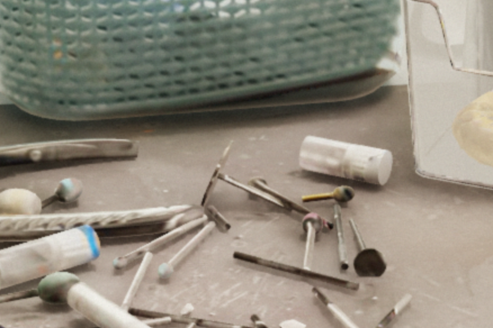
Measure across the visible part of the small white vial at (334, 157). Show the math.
True size ~ 3.1 cm
Edges: (299, 150), (391, 169)
Size in the image = sqrt((391 - 299)**2 + (169 - 150)**2) = 94 px
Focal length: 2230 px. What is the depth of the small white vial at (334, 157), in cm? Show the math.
Distance = focal length * true size / size in the image = 2230 * 3.1 / 94 = 73.5 cm
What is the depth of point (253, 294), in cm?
66.9
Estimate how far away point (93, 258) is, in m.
0.687
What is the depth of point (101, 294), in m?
0.647
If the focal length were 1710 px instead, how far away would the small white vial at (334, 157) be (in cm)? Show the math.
Distance = focal length * true size / size in the image = 1710 * 3.1 / 94 = 56.4 cm
